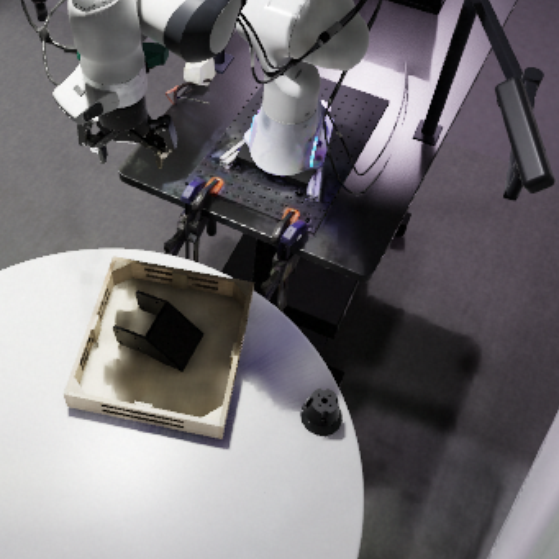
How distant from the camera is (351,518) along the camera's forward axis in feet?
4.203

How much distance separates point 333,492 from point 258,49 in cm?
79.9

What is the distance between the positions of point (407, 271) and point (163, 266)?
1.603m

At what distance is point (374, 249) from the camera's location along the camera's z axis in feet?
5.218

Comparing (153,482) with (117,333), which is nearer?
(153,482)

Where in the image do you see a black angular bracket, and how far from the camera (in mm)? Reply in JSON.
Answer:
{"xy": [166, 343], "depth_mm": 1380}

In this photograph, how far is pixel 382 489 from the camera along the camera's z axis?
242.7 centimetres

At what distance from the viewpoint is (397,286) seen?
286.1 cm

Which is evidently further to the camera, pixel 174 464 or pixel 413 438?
pixel 413 438

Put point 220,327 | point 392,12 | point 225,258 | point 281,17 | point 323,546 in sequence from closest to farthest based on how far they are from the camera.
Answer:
point 323,546 < point 281,17 < point 220,327 < point 392,12 < point 225,258

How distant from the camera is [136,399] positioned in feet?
4.453

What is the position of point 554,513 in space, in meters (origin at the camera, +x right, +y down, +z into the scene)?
(0.625, 0.532, 1.830)

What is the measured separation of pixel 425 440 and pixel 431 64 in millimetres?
1217

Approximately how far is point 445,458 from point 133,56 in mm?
1889

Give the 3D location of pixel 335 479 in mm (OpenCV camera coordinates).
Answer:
(91, 335, 1315)

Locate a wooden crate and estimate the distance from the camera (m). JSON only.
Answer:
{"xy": [89, 384], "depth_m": 1.364}

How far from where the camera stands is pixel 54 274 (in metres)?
1.488

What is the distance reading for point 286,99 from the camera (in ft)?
4.816

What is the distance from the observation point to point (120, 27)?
3.027ft
